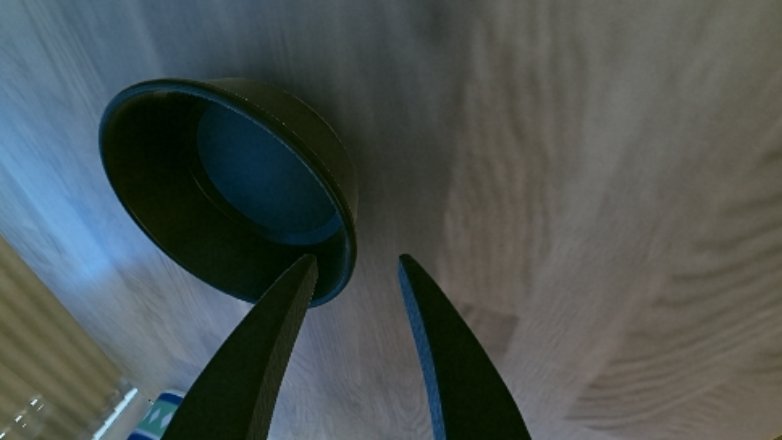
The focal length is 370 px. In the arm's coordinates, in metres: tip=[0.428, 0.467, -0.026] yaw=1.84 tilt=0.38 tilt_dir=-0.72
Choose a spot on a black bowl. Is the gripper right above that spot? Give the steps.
Black bowl: at (243, 204)
Spot straight below the gripper: (388, 200)
Offset right in the picture ≈ -0.087 m
Offset up in the picture ≈ -0.021 m
Picture right, in the arm's axes = (cos(yaw), sin(yaw)) = (cos(1.84), sin(1.84)) = (-0.266, 0.964)
Picture up, in the arm's axes = (-sin(yaw), cos(yaw)) = (-0.964, -0.266)
Move = offset right × picture right + offset up × picture up = -0.087 × (-0.266, 0.964) + (-0.021) × (-0.964, -0.266) = (0.043, -0.078) m
Target = tip + move = (0.428, 0.467) + (0.043, -0.078) = (0.471, 0.389) m
Length of the move = √(0.043² + (-0.078)²) = 0.089 m
Lined up (within 0.02 m)? 0.089 ≥ 0.02, so no
